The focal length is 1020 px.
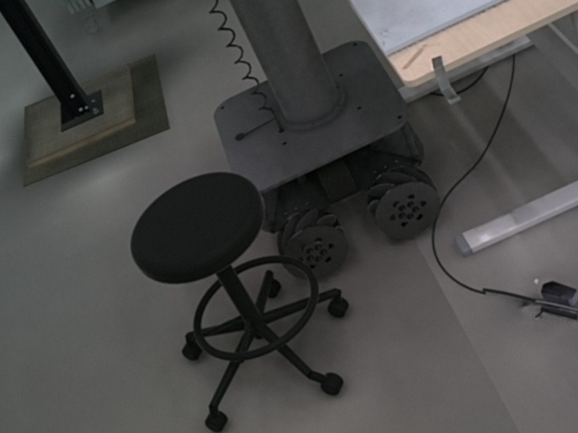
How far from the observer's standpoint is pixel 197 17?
4.087 m

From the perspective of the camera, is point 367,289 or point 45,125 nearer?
point 367,289

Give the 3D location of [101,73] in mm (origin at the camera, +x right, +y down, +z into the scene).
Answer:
(-746, -572, 4050)

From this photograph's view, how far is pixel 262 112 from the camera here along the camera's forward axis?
2.843m

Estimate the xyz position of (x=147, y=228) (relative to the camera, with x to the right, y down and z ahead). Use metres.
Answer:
(-0.320, 0.027, 2.294)

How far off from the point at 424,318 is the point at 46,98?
2.176 meters

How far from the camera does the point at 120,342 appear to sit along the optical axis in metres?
2.827

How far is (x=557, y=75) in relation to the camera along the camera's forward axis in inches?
116.40

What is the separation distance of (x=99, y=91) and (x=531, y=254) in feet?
6.544

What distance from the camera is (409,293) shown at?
8.367ft

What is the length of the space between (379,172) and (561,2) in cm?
75.1

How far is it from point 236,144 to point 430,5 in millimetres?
761

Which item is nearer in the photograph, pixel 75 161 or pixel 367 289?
pixel 367 289

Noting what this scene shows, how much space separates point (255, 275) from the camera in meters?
2.818

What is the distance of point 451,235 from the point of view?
2645 mm

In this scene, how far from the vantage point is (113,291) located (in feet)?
9.864

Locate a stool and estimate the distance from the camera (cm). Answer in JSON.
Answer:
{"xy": [208, 227], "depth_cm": 221.1}

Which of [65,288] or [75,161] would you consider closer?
[65,288]
